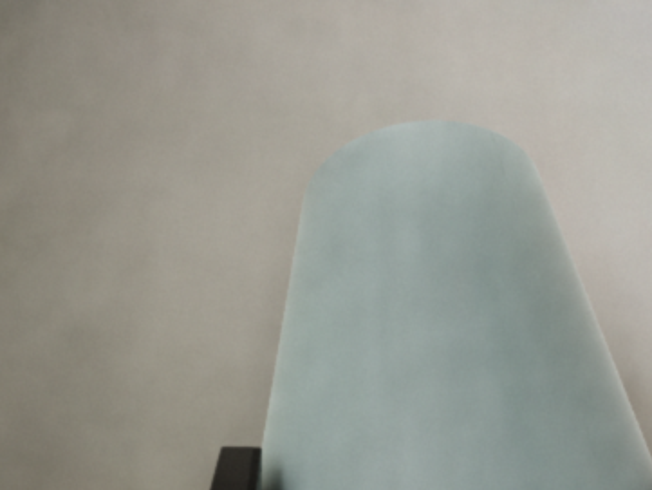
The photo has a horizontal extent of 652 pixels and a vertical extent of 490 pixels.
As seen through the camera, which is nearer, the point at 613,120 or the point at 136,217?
the point at 136,217

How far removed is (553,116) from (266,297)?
113mm

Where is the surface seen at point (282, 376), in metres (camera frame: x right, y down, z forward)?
(-0.008, 0.025, 0.171)

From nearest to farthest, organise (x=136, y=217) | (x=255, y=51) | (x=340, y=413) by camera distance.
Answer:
(x=340, y=413), (x=136, y=217), (x=255, y=51)

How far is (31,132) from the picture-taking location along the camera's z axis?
10.58 inches

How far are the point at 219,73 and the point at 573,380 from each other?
0.17 m

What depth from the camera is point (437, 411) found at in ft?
0.47

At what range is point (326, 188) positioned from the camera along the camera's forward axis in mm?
195

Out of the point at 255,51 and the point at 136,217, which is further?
the point at 255,51

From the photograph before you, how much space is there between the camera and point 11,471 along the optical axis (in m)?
0.22

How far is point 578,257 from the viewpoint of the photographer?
0.891ft

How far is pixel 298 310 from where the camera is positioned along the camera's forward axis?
0.584 feet

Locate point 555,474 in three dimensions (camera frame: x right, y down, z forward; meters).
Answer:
(0.034, 0.034, 0.135)

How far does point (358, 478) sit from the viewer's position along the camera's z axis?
0.14 m

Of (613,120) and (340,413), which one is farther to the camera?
(613,120)

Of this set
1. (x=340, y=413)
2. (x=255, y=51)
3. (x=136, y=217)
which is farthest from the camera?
(x=255, y=51)

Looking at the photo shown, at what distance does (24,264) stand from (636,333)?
6.73 inches

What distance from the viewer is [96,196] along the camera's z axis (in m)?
0.26

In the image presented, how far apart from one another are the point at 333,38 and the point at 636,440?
18.4 cm

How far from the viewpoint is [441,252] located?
16.7 cm

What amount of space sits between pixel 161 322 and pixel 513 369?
4.84 inches

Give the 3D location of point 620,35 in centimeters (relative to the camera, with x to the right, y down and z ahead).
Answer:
(9.6, -6.8, 30.7)

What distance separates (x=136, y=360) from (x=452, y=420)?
12.1 centimetres
